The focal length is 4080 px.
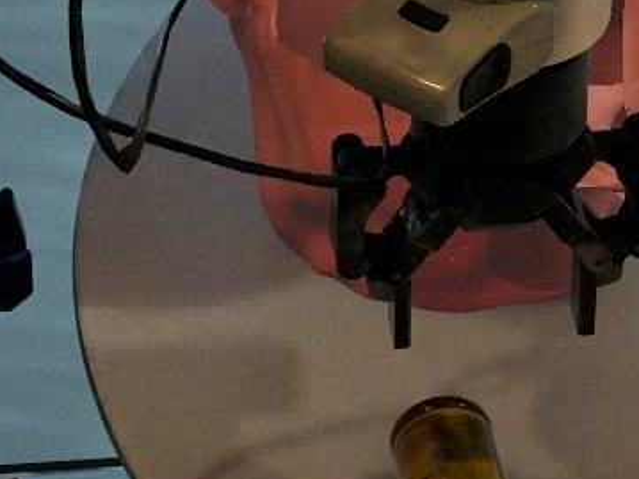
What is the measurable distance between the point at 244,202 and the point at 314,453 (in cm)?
19.2

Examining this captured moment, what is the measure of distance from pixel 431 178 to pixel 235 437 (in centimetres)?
23.9

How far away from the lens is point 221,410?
194.1 centimetres

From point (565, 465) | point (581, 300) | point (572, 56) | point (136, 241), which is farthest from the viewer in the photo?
point (136, 241)

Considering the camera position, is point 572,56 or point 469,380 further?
point 469,380

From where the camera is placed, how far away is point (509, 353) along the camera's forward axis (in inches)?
77.85

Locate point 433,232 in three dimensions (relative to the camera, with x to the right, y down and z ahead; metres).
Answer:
(0.049, -0.003, 1.749)

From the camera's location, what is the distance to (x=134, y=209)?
2.058 m

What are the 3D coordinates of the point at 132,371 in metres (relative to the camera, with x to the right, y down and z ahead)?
(-0.090, 0.063, 1.961)

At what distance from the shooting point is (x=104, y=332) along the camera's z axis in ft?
6.507

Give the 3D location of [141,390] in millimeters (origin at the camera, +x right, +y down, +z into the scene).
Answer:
(-85, 72, 1950)

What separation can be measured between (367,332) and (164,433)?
12.3 centimetres

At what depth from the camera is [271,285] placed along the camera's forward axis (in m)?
2.013

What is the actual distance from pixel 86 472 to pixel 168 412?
149.7 cm

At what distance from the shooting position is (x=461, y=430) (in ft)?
6.105

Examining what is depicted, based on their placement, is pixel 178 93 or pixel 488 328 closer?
pixel 488 328

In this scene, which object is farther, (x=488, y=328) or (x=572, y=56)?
(x=488, y=328)

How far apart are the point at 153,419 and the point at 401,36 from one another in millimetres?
356

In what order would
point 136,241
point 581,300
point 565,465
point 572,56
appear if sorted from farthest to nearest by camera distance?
point 136,241
point 565,465
point 581,300
point 572,56

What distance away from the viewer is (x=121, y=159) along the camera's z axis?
1.576 metres

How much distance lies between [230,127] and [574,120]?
1.411 feet

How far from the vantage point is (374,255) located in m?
1.766

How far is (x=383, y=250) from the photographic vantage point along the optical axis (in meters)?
1.769
